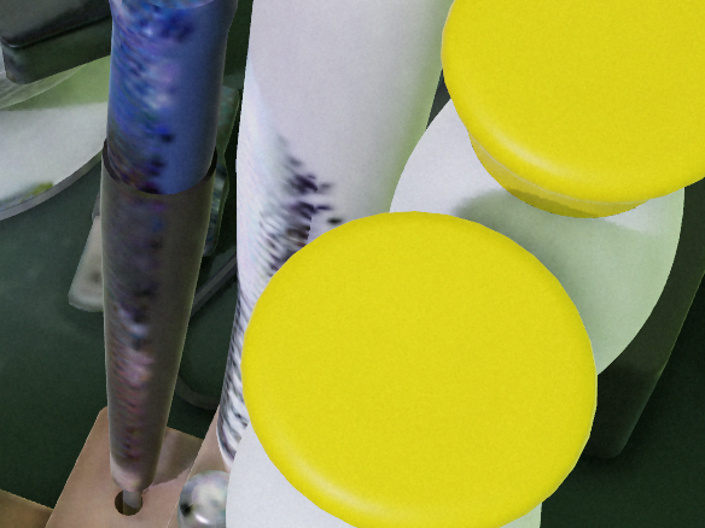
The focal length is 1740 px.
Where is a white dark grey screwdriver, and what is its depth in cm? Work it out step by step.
Pixel: (438, 440)
Edges: (250, 419), (580, 453)
Size in pixels = √((580 − 250)² + (453 − 419)²) = 332 px
Actual size ≈ 1.3 cm
Depth = focal length × actual size / size in pixels = 1740 × 1.3 / 332 = 6.8 cm
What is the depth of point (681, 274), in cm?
25.2
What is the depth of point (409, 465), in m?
0.068
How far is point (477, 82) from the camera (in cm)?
7.8
